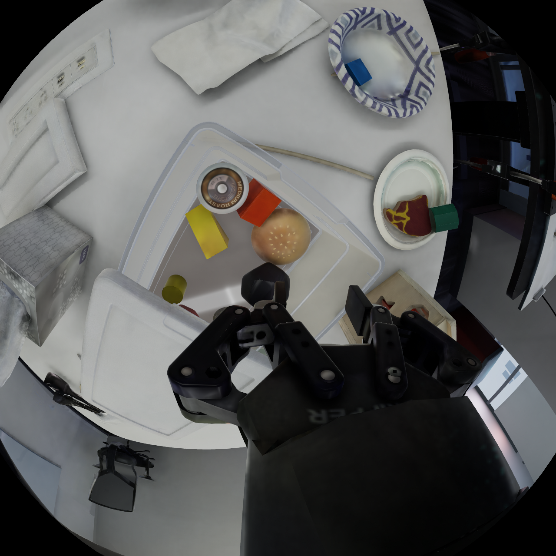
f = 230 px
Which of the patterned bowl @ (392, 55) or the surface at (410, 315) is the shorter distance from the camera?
surface at (410, 315)

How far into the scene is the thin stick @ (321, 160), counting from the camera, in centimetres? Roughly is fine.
24

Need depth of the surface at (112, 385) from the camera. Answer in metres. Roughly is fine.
0.23

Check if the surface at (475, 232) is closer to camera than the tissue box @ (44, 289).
nope

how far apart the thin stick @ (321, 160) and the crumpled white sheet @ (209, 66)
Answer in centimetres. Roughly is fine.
17

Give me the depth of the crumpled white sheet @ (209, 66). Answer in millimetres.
153

